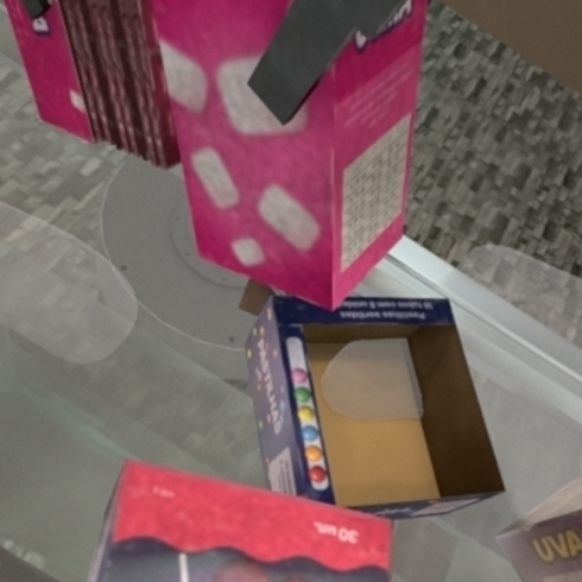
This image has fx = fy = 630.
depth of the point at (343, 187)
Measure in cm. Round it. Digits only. 21
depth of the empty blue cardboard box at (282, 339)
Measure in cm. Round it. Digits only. 35
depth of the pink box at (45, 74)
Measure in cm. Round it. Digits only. 35
